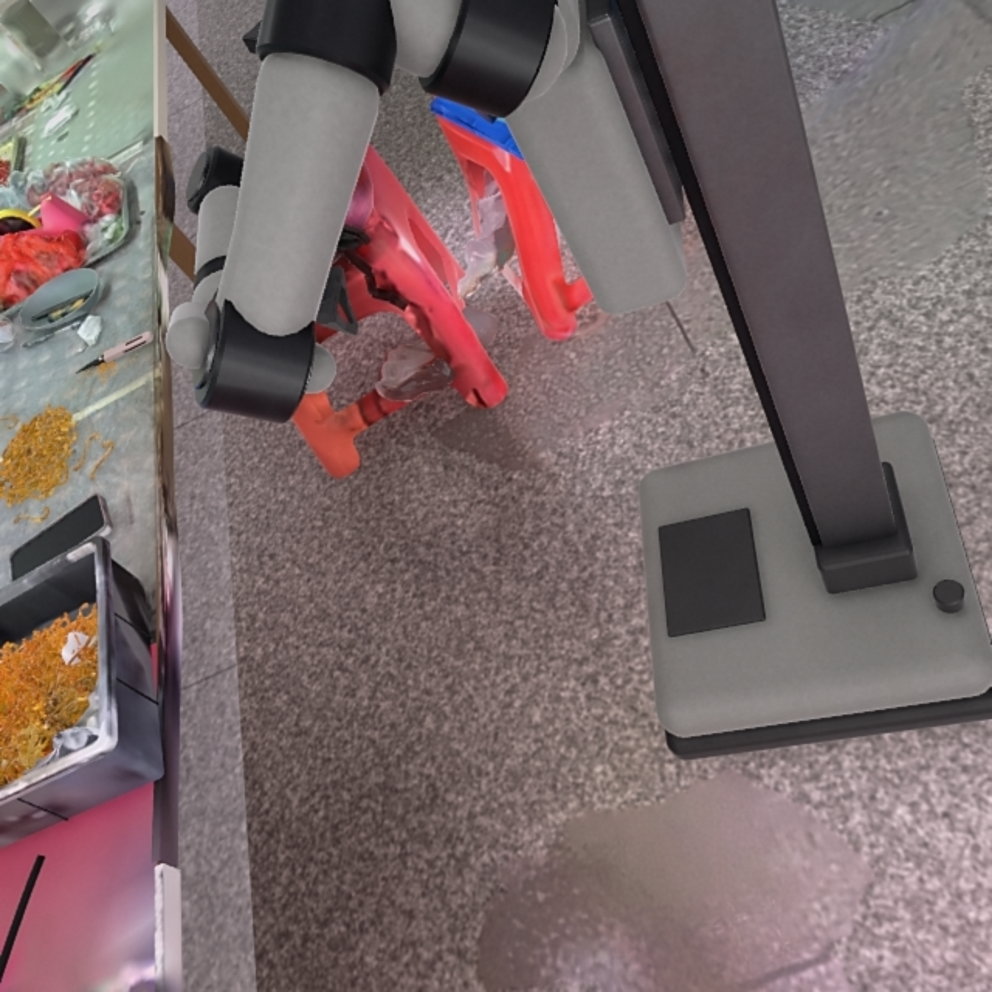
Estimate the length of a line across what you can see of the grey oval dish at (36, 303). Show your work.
True span: about 16.0 cm
Edges: (20, 320), (98, 280)
Span in the image = sqrt((98 - 20)^2 + (320 - 280)^2) = 88 px
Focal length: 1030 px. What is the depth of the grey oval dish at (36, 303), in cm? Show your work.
Depth = focal length * true span / span in the image = 1030 * 16.0 / 88 = 187.3 cm
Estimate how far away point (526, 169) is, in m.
2.013
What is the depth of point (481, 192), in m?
2.389
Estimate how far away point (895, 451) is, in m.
1.578
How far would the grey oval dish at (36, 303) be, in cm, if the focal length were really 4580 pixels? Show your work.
Depth = focal length * true span / span in the image = 4580 * 16.0 / 88 = 832.7 cm
